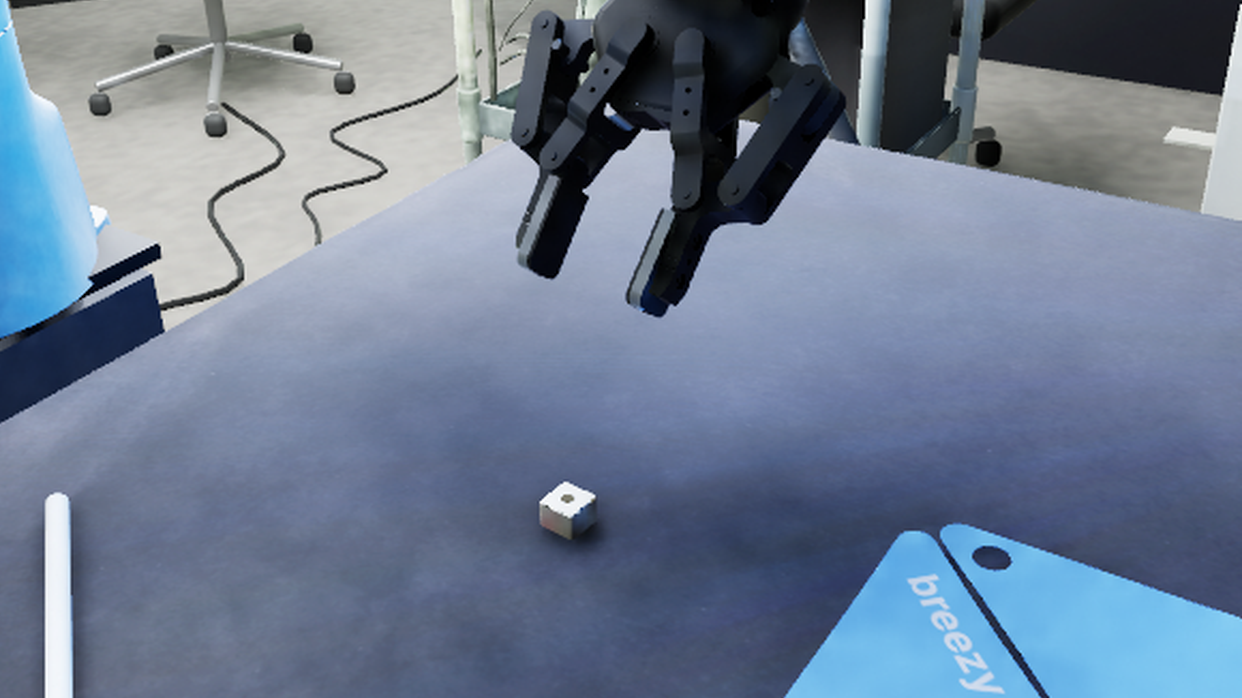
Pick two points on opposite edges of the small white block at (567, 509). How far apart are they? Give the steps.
True size ≈ 2.2 cm
Edge pixels: (544, 498), (593, 522)
Size in the image = sqrt((593 - 544)^2 + (522 - 498)^2) = 55 px
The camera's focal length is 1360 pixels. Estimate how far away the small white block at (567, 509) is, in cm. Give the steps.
Depth = focal length * true size / size in the image = 1360 * 2.2 / 55 = 54.4 cm
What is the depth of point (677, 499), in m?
0.547
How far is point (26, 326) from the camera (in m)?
0.689
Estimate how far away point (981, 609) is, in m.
0.484
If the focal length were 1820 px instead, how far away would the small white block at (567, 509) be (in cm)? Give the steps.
Depth = focal length * true size / size in the image = 1820 * 2.2 / 55 = 72.8 cm
